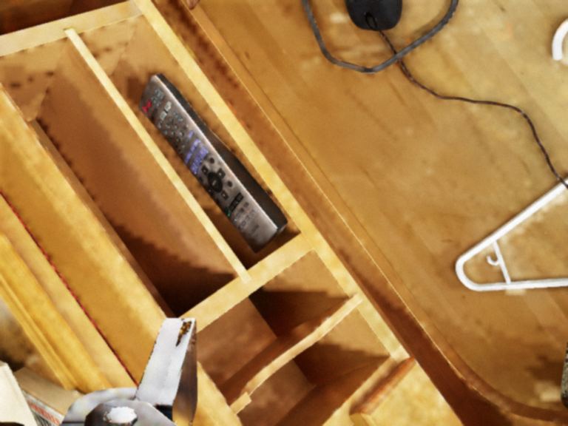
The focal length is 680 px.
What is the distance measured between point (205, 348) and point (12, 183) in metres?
0.29

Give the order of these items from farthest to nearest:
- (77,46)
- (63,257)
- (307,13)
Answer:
(307,13)
(77,46)
(63,257)

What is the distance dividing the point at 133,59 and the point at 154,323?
326 mm

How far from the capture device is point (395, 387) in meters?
0.58

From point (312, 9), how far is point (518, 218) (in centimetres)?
29.8

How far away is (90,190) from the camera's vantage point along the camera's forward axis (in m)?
0.68

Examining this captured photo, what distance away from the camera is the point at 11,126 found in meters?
0.46

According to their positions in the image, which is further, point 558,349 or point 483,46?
point 558,349

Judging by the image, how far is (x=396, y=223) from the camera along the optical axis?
76.2cm

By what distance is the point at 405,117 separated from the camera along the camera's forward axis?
0.69 metres

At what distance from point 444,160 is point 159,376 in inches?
23.34

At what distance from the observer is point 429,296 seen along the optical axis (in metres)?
0.78

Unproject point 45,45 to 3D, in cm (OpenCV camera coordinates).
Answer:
(-20.2, -14.2, 57.5)

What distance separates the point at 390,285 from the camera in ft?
2.57

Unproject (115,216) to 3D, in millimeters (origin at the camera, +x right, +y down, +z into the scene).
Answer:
(-167, 3, 672)

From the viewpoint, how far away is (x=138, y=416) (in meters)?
0.10

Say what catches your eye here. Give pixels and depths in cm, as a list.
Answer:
- white hanger [459,261]: 71.6 cm

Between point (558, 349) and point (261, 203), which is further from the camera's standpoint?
point (558, 349)
